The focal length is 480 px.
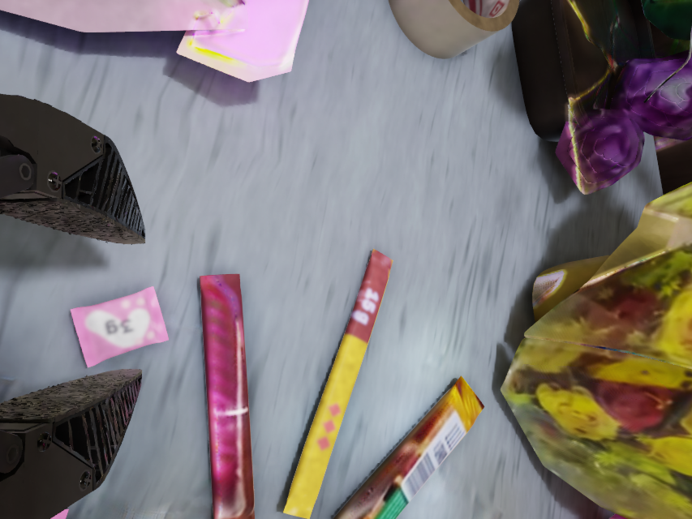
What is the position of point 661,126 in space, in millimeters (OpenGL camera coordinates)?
(246, 104, -391)

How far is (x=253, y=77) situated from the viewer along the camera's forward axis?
24.7 cm

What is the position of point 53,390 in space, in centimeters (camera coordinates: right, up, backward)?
(-9.5, -4.2, -15.0)

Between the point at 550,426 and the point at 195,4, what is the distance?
0.36 m

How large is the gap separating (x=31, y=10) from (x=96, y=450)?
0.636 ft

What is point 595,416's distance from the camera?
0.32 metres

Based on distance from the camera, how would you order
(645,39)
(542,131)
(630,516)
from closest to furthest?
(630,516) → (542,131) → (645,39)

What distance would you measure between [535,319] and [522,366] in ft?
0.20

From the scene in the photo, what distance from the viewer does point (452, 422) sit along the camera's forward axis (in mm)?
338

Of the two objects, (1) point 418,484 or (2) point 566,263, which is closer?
(1) point 418,484

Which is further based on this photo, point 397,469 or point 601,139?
point 601,139

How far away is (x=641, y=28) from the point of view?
0.47 m

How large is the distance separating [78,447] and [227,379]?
0.12 metres

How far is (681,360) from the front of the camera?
0.29 meters

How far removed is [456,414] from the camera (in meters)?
0.34

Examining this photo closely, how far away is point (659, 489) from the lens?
0.34 metres

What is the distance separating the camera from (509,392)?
37.1 cm
